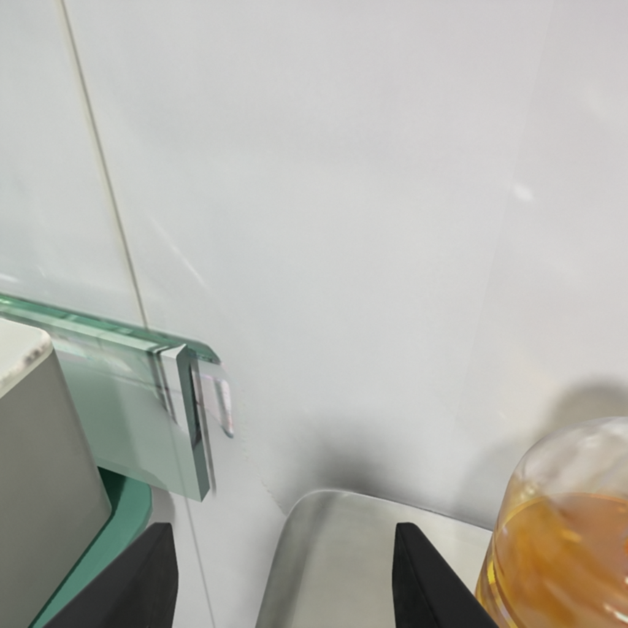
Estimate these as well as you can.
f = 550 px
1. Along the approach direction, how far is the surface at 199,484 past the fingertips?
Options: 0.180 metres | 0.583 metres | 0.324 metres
0.180 metres
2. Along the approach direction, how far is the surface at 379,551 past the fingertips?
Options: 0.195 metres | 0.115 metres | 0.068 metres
0.115 metres
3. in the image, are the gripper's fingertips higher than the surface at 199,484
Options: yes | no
no
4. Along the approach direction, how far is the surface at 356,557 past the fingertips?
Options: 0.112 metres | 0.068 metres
0.112 metres
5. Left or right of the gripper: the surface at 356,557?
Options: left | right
right
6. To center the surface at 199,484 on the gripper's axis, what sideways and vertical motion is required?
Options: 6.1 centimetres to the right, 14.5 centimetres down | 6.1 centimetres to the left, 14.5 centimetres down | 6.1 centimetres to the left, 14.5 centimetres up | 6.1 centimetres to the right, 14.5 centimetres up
6.1 centimetres to the left, 14.5 centimetres down
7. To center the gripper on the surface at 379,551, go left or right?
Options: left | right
right
